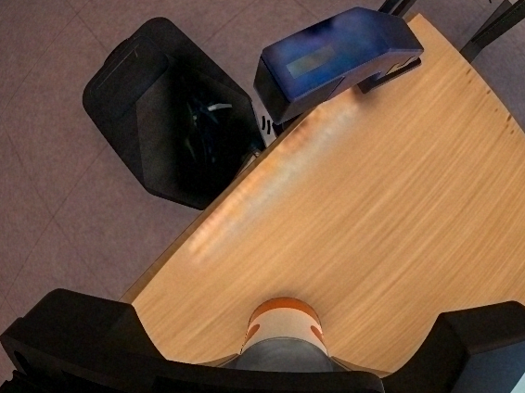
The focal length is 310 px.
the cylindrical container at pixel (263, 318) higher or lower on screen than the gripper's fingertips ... higher
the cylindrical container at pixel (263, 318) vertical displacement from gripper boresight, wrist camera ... 14 mm up
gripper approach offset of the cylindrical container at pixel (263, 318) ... 20 mm
